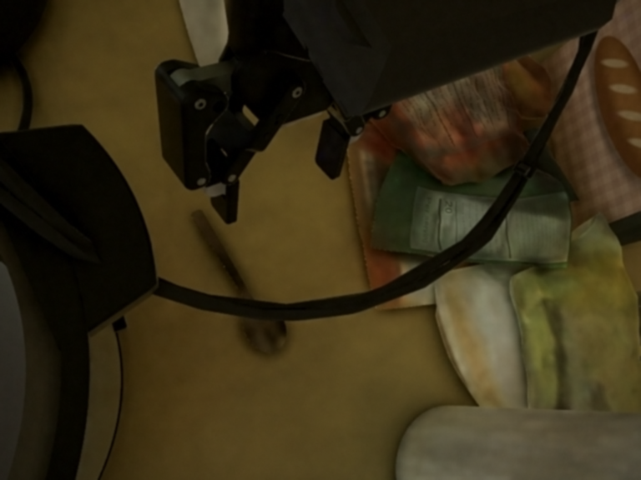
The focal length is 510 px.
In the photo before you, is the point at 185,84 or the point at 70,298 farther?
the point at 185,84

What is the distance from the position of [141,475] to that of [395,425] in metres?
0.20

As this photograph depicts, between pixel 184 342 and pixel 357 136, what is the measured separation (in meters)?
0.21

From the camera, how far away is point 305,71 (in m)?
0.25

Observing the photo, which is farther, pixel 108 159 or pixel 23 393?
pixel 23 393

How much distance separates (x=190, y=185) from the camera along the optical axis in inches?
9.94

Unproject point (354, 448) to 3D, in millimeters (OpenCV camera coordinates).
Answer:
(28, 172, 418)

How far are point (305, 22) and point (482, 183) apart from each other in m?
0.37

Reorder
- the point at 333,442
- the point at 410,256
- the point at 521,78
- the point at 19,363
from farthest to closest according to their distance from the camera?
the point at 521,78
the point at 410,256
the point at 333,442
the point at 19,363

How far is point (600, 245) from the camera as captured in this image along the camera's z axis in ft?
1.55

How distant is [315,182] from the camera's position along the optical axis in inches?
18.54

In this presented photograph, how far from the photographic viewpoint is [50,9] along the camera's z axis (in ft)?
1.44

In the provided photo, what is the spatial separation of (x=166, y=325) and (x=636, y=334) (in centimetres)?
41.6

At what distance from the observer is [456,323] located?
44.9 centimetres

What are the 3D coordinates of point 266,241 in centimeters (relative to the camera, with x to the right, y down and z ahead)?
(-4.7, 0.1, 44.2)

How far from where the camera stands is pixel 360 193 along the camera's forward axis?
0.47 m

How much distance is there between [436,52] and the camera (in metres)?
0.14
